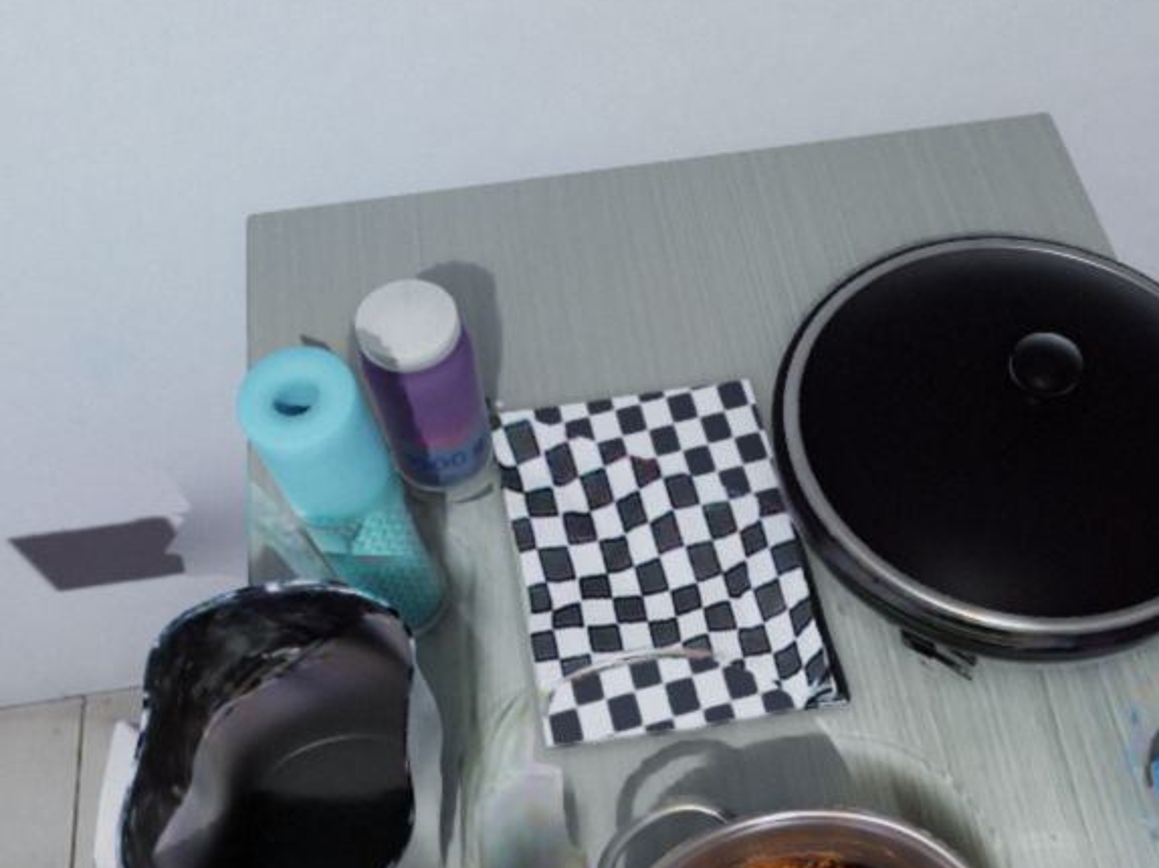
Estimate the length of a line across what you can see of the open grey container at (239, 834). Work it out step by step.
True size ≈ 18.7 cm
Edges: (127, 785), (442, 785)
Size in pixels = 442 − 127 = 315 px
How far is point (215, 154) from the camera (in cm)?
103.0
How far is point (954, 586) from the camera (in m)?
0.820
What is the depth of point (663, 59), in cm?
101.8
